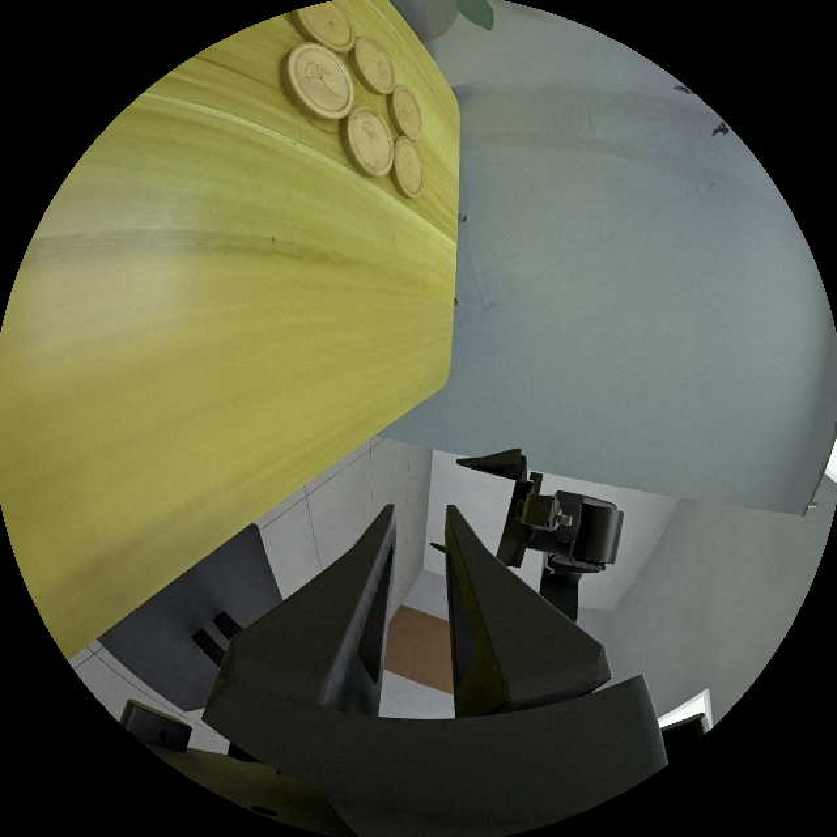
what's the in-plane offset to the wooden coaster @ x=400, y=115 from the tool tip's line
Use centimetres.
left by 2.5, then up by 28.1

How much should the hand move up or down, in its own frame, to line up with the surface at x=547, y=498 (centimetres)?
down by 6.9

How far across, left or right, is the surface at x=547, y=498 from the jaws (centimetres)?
right by 9.8

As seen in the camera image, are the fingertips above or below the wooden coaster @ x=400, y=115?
below

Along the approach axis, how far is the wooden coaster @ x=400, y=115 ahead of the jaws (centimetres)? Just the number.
23.8

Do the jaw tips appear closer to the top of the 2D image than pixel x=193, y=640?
yes

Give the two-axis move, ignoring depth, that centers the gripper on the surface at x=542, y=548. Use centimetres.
right by 12.7, then down by 16.3

